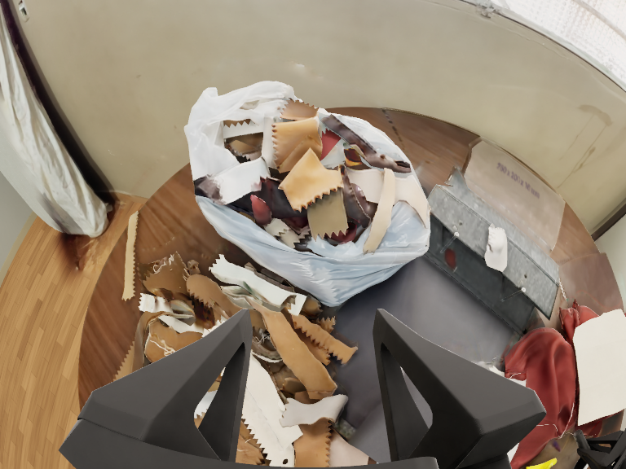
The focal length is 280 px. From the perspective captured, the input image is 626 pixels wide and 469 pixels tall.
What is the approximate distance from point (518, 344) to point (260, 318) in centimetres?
36.9

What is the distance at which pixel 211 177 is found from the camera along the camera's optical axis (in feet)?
1.043

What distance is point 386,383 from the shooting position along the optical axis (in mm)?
91

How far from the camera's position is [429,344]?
0.073 meters

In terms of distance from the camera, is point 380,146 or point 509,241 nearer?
point 380,146

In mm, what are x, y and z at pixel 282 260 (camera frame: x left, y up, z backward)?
(34, -30, -309)

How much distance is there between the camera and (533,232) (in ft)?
1.347

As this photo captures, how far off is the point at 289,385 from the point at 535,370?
1.146ft

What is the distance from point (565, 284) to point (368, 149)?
460mm

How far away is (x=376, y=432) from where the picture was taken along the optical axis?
0.898 ft

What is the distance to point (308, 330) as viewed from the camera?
32.1cm

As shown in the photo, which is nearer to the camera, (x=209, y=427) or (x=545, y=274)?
(x=209, y=427)

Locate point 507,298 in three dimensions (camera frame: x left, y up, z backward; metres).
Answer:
(-0.289, -0.095, -0.335)

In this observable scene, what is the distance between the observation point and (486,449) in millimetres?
38

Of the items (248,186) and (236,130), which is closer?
(248,186)

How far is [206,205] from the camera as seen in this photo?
1.070 feet

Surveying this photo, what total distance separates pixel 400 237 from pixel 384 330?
0.223 m

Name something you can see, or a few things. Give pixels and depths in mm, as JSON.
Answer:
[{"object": "white zigzag strip", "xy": [238, 278], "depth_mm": 364}, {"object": "small white scrap", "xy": [495, 244], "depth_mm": 330}, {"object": "white plastic bag", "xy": [403, 238], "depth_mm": 306}, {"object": "grey case", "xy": [465, 260], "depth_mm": 394}]
